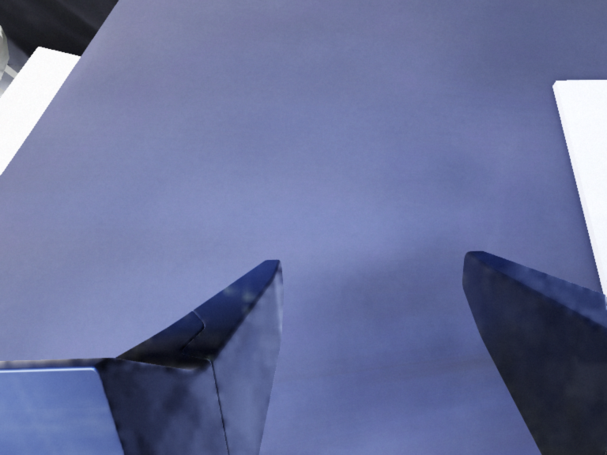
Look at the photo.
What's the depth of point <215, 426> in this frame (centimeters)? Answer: 5.8 centimeters
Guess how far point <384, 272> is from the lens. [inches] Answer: 11.8 inches
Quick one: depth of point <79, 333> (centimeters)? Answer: 29.6 centimeters
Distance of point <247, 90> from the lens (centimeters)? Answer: 37.2 centimeters
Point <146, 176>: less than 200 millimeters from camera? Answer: no
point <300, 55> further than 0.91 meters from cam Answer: no
